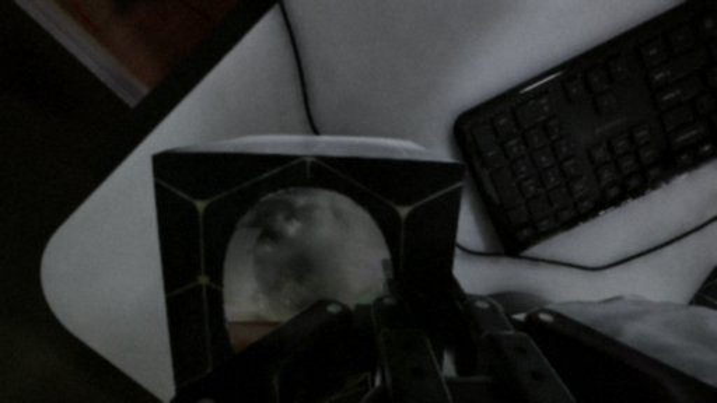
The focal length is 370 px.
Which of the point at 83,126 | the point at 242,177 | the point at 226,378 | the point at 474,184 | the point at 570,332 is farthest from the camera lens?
the point at 83,126

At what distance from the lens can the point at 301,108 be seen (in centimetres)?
31.3

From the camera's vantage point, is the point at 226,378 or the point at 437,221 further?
the point at 437,221

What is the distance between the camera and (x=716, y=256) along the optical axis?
14.68 inches

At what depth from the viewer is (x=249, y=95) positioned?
0.308 metres

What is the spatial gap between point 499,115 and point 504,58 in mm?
49

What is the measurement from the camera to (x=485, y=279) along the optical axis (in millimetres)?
366

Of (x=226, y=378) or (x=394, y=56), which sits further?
(x=394, y=56)

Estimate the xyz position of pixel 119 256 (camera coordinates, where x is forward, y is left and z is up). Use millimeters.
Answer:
(339, 219, -51)

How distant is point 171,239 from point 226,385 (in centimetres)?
7.5

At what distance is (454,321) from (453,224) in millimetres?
34

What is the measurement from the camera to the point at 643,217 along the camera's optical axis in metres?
0.357

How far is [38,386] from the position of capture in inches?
13.36

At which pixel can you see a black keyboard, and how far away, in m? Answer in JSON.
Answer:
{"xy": [629, 91], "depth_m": 0.308}

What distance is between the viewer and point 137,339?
36.3 cm

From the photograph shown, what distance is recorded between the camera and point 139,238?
0.336m

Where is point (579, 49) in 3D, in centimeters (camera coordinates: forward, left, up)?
(31.3, -18.7, 12.9)

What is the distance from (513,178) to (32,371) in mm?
474
